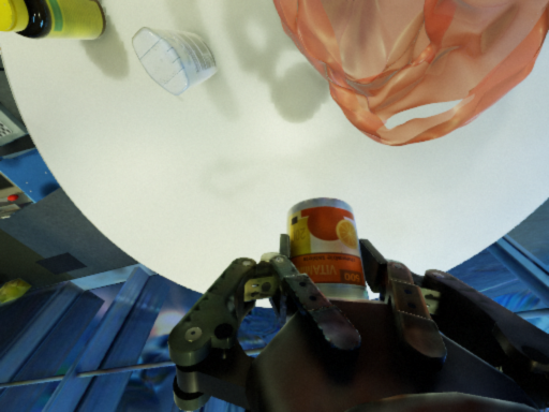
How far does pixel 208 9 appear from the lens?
0.235 meters

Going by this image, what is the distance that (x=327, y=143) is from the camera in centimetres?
33.0

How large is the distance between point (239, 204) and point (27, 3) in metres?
0.316

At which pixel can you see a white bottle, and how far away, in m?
(199, 58), 0.209 m

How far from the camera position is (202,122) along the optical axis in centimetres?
31.2

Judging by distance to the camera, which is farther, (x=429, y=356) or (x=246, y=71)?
(x=246, y=71)

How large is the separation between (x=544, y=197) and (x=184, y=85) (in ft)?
2.055

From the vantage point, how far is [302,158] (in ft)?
1.135

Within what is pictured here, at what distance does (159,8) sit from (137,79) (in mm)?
87

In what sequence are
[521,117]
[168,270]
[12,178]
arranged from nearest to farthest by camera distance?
[521,117] < [168,270] < [12,178]

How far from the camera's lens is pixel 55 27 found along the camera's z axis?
0.618ft

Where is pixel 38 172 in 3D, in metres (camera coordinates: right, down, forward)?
(-1.482, -0.212, 1.310)

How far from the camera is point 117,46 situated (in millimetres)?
256

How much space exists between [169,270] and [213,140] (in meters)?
0.392

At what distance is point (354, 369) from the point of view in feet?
0.208

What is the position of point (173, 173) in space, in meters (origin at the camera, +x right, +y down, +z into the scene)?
(-0.177, -0.057, 0.365)

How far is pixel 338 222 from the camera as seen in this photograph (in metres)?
0.145

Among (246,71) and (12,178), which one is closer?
(246,71)
